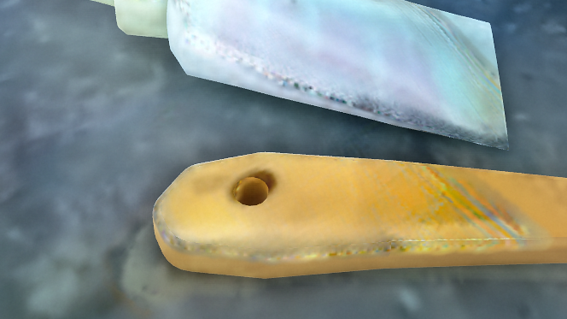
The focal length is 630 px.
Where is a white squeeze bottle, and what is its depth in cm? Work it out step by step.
Position in the image: (327, 52)
Edges: (167, 4), (500, 85)
Apparent size = sqrt((500 - 167)**2 + (85 - 4)**2) = 343 px
Actual size ~ 9.0 cm
Distance = focal length * actual size / apparent size = 630 * 9.0 / 343 = 16.5 cm
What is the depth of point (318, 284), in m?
0.131
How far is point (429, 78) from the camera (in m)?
0.162
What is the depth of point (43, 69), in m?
0.156
